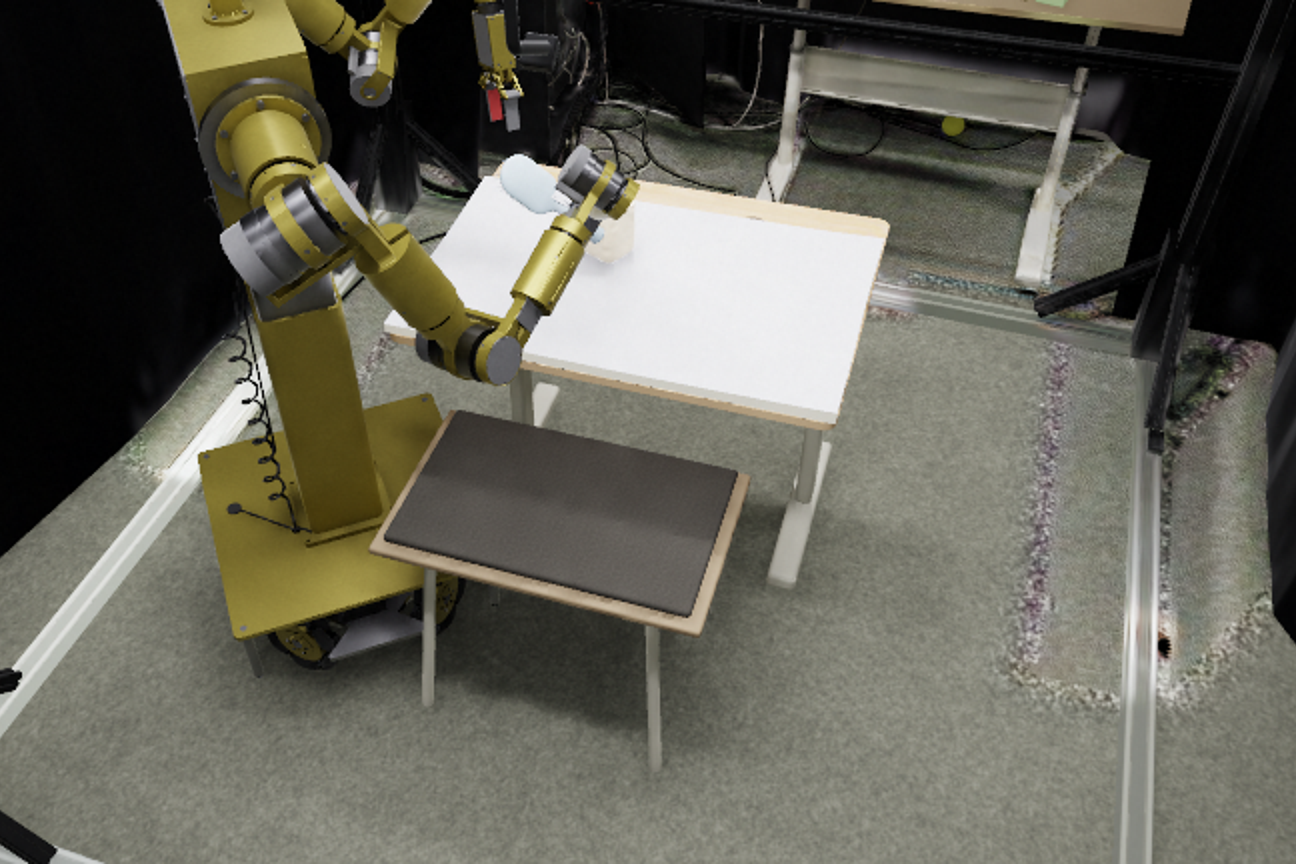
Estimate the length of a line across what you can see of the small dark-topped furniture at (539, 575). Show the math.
Actual size ≈ 57.5 cm
Edge pixels: (380, 529), (703, 623)
Size in pixels = sqrt((703 - 380)^2 + (623 - 529)^2) = 336 px
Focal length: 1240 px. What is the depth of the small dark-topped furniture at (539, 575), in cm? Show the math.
Distance from the camera = focal length * actual size / size in pixels = 1240 * 57.5 / 336 = 212.2 cm
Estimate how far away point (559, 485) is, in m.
2.197
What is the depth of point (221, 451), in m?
2.536
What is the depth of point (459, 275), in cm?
227.7
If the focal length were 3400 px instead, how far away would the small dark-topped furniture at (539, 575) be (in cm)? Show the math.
Distance from the camera = focal length * actual size / size in pixels = 3400 * 57.5 / 336 = 581.8 cm
